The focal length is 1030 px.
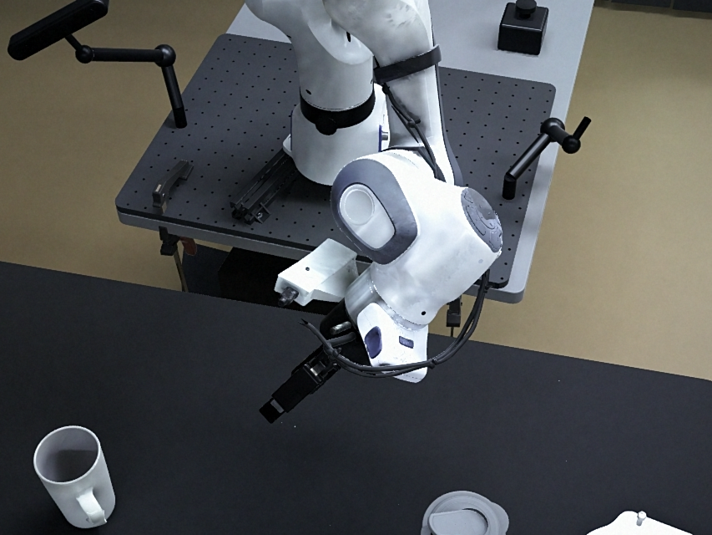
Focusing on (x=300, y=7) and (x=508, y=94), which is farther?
(x=508, y=94)

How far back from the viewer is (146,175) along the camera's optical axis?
5.567 ft

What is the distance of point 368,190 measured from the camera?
1.035 meters

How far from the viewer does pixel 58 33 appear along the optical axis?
147.9 cm

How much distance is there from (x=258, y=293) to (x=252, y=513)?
794mm

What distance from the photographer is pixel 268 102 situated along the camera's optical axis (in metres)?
1.820

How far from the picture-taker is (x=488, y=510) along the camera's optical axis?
108.2 cm

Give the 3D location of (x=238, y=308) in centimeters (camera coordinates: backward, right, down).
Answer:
(-158.0, -18.2, 6.3)

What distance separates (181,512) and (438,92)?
646 mm

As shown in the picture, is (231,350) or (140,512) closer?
(140,512)

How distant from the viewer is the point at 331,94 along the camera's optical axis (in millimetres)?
1496

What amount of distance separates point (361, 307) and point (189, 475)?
17.81 inches

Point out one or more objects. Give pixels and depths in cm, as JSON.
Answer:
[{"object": "white mug", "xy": [73, 475], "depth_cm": 135.5}]

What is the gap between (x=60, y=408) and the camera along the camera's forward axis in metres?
1.463

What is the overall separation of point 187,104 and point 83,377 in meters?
0.563

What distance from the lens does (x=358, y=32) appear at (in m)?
1.051

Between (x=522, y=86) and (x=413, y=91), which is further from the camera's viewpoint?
(x=522, y=86)

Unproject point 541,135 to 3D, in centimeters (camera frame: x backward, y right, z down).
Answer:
(-162.7, 29.3, -20.8)
